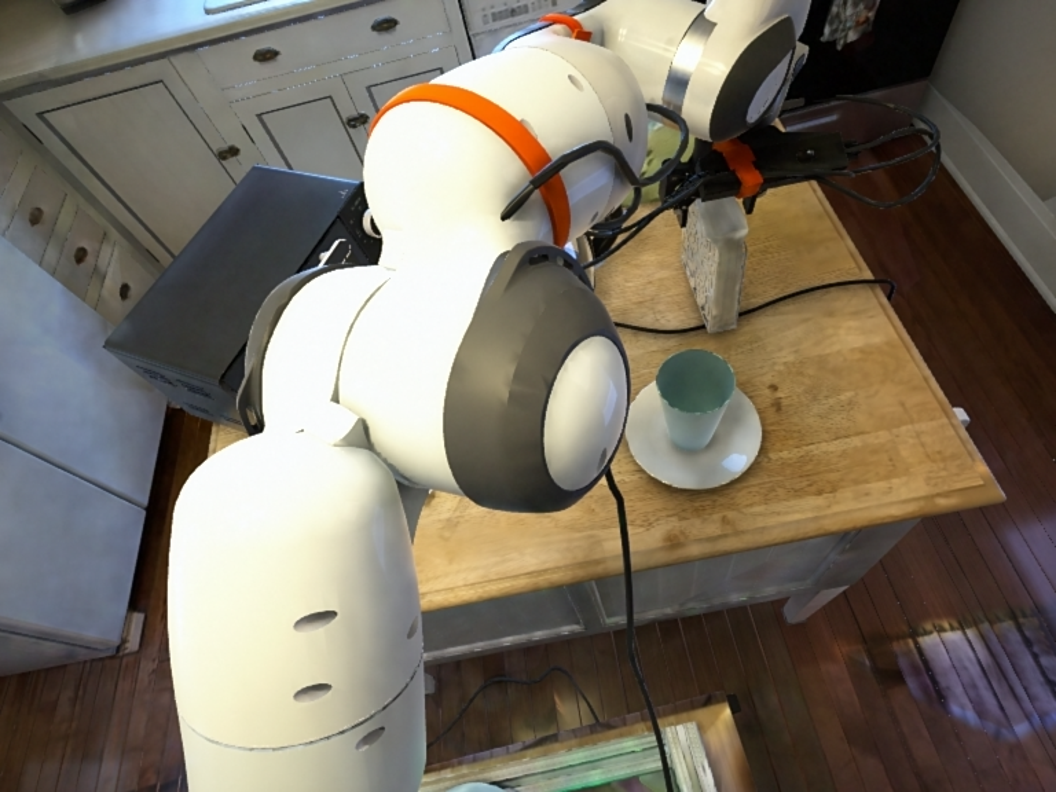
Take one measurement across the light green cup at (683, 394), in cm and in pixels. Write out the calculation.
Actual span ≈ 8.4 cm
Opposite edges: (655, 380), (722, 414)
Apparent span = √((722 - 655)² + (414 - 380)²) = 75 px
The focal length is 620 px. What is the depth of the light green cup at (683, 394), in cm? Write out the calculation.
Depth = focal length × actual span / apparent span = 620 × 8.4 / 75 = 69.4 cm
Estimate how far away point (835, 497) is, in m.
0.74
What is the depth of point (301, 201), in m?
0.88
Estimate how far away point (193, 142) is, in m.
1.97
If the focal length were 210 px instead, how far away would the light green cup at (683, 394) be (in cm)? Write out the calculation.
Depth = focal length × actual span / apparent span = 210 × 8.4 / 75 = 23.5 cm
